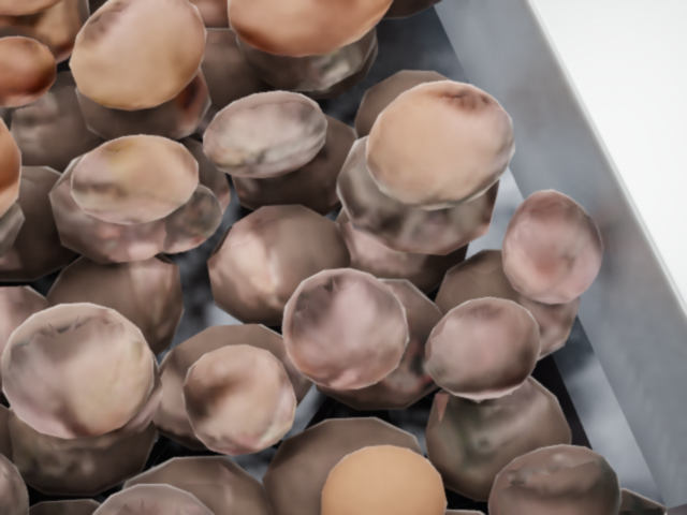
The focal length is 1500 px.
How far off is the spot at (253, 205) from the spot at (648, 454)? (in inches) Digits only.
4.6
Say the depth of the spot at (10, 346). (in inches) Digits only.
12.6
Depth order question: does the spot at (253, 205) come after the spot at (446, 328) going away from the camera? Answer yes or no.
yes
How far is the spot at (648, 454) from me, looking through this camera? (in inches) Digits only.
14.4
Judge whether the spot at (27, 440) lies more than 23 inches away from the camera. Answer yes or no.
no
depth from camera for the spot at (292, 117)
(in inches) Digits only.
14.3
